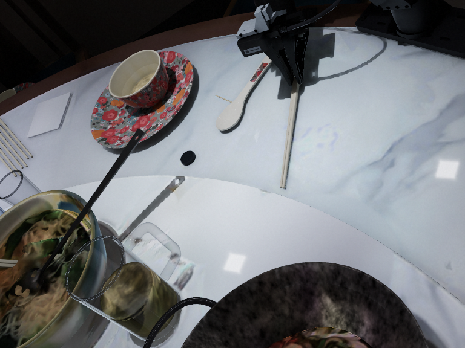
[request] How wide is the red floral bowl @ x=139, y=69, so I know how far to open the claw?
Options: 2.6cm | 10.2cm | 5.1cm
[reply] 10.2cm
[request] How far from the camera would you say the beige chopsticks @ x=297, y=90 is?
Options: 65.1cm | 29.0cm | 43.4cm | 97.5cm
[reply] 97.5cm
